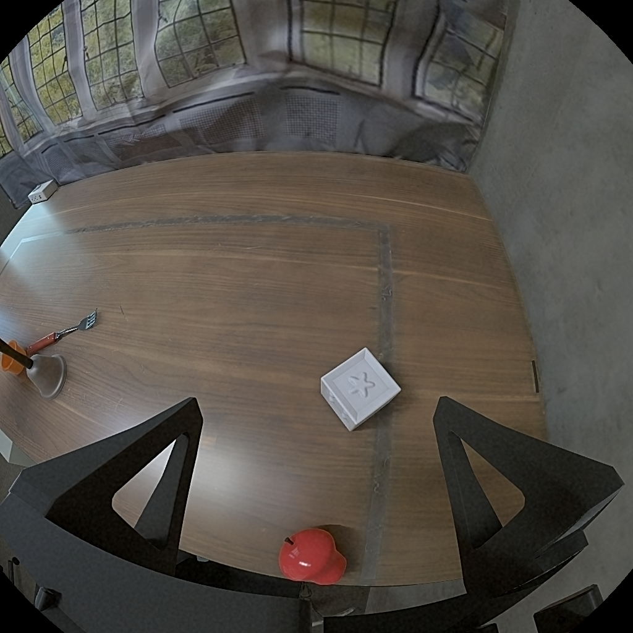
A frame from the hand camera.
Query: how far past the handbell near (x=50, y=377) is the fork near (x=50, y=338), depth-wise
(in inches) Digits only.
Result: 1.8
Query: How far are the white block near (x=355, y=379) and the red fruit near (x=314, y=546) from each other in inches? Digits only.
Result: 6.1
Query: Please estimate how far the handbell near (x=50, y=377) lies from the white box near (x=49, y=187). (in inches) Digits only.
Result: 33.3
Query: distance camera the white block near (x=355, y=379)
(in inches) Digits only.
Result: 9.8
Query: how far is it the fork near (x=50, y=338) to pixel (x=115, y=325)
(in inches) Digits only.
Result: 6.0
